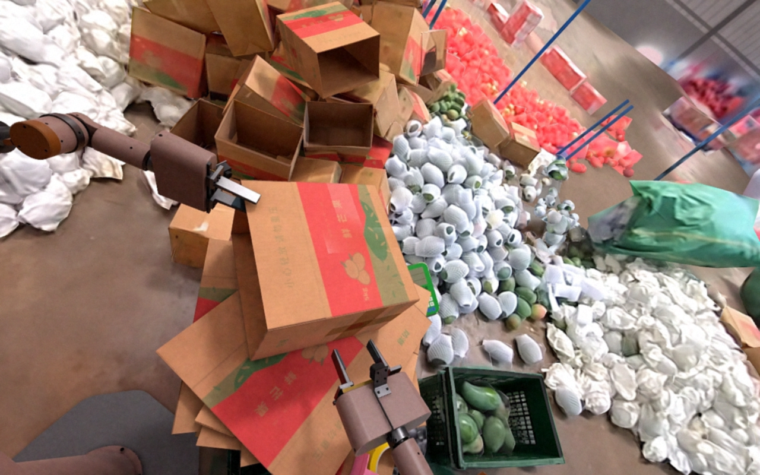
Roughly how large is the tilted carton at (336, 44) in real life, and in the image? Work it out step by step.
Physical span ≈ 42.7 cm
Endpoints: (286, 61), (377, 32)
Span in the image = √((377 - 286)² + (61 - 32)²) = 96 px
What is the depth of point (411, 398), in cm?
55.4
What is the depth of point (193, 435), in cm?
112.0
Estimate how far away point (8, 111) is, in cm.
115.5
